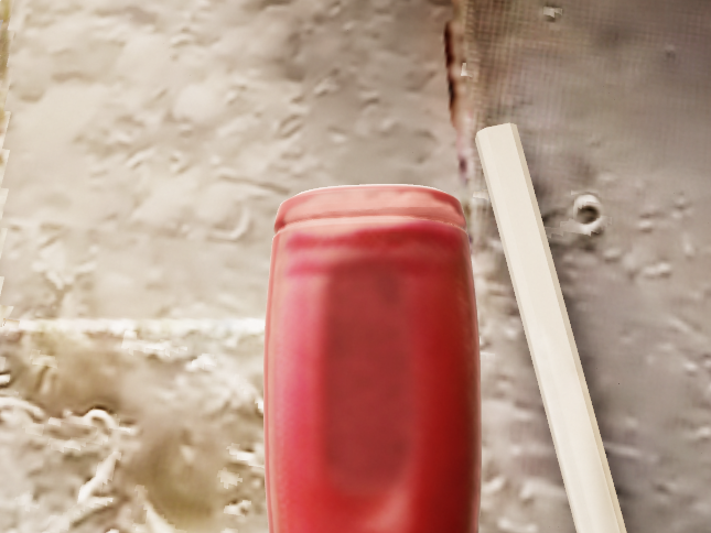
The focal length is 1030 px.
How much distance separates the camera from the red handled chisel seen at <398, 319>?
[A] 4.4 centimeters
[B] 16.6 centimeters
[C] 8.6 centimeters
B

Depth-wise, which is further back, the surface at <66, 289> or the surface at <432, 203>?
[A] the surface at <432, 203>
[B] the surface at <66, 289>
B

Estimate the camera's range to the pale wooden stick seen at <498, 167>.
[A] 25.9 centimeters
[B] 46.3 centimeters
A

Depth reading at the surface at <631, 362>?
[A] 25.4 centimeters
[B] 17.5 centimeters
A

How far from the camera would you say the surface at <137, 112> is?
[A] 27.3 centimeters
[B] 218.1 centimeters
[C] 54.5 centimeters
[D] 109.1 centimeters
A

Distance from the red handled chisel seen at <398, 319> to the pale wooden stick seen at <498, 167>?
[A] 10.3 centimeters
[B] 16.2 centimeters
A

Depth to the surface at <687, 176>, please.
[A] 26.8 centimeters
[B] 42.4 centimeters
A

